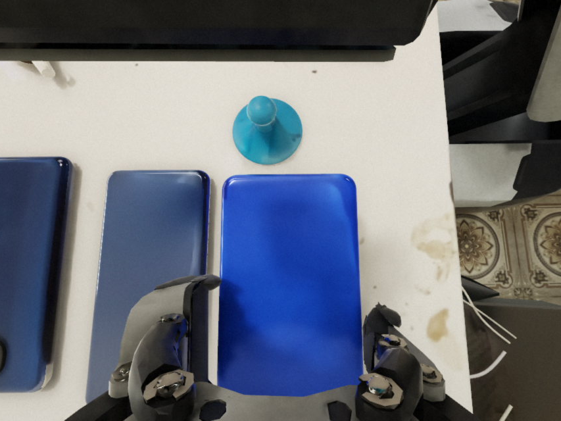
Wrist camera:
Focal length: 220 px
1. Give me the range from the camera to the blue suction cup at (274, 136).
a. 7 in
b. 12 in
a.
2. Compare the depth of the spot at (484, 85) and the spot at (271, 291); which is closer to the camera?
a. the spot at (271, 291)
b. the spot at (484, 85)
a.
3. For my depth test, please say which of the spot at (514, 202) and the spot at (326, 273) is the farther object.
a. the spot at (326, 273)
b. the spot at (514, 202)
b.
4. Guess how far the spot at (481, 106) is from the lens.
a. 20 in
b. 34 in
a.
